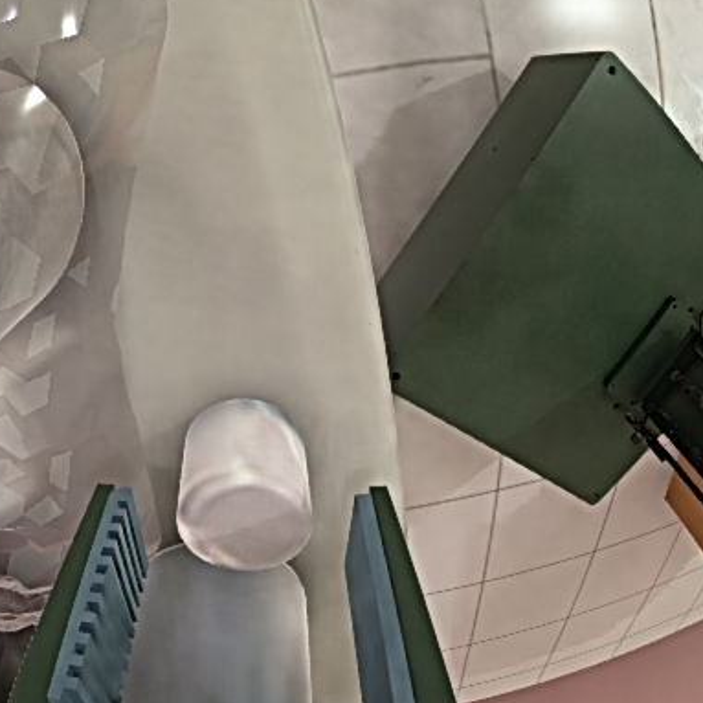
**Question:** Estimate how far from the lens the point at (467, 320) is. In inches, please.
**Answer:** 24.6 inches

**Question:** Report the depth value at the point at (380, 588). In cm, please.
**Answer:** 7.8 centimetres

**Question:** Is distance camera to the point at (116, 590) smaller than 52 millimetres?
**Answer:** No

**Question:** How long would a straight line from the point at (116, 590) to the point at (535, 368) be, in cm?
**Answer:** 66.4 centimetres

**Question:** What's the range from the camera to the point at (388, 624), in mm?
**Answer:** 71 millimetres

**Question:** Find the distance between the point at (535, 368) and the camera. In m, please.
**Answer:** 0.673 metres

